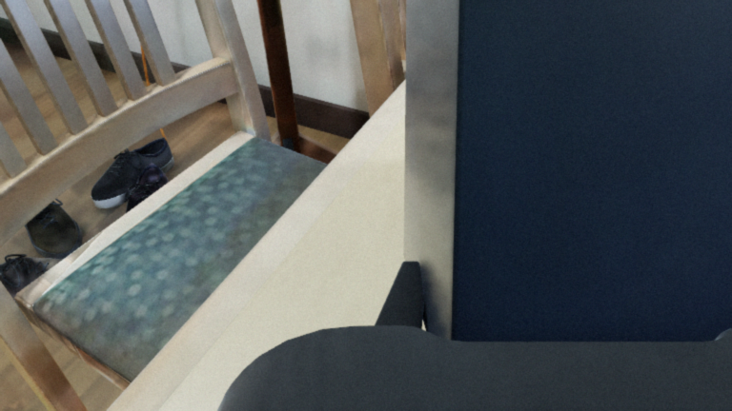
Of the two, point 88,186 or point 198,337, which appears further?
point 88,186

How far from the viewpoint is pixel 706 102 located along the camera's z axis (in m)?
0.09

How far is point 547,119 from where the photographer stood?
0.09 metres

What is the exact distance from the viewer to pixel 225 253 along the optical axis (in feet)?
2.27

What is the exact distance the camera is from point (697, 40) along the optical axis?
0.09 meters

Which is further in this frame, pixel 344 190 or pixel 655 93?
pixel 344 190

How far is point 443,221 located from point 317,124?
1.62 meters

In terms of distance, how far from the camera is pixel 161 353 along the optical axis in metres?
0.26

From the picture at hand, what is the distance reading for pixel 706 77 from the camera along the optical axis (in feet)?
0.28

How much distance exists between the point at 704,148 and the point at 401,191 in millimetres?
238

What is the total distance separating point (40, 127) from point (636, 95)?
0.75 m

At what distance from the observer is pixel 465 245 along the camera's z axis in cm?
9.0

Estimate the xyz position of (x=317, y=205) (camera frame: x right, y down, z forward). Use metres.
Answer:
(-0.025, 0.000, 0.319)

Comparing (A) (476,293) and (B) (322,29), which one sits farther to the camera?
(B) (322,29)

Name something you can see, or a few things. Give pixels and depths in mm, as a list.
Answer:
- chair (167, 264): 686 mm

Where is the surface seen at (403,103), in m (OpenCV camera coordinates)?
(0.024, -0.065, 0.388)

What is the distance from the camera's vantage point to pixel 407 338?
3.7 cm

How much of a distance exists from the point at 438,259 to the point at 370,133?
262 millimetres
